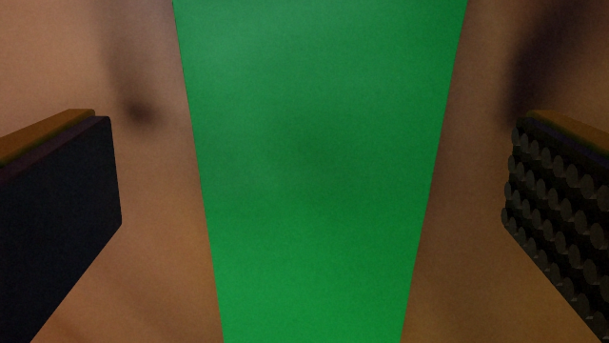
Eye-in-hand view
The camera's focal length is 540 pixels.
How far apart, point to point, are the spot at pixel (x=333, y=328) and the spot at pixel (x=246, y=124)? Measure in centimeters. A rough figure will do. Somewhere around 7 cm.
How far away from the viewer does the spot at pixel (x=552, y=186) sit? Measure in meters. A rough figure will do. 0.08 m from the camera.
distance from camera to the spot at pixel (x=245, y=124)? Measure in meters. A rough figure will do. 0.11 m.
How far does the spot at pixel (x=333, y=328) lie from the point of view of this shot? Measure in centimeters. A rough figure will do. Somewhere near 15 cm.
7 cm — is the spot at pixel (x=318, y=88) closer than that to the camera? no
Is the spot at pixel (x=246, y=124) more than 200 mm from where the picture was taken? no
